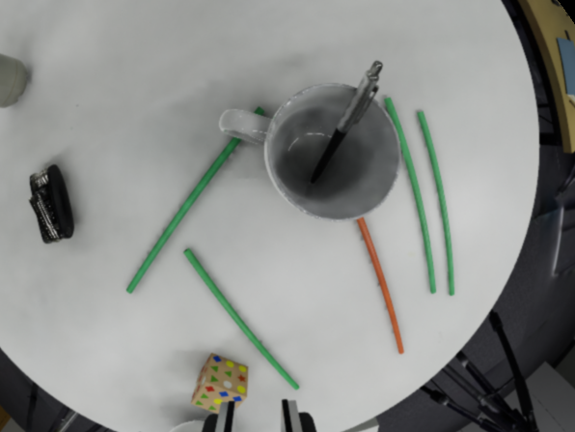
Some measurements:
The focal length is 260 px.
Horizontal and vertical move so the jaws point at the green straw at <172, 225>, in millimeters? Approximately 88 millimeters to the left and 94 millimeters up.
Which is closer to the gripper's fingertips, the spot at pixel <362, 315> or the spot at pixel <231, 261>? closer: the spot at pixel <231, 261>
Tell me whether the hand should shift up or down, as the wrist camera sees it, to point at the pen at <364, 91>. Up from the camera's view.
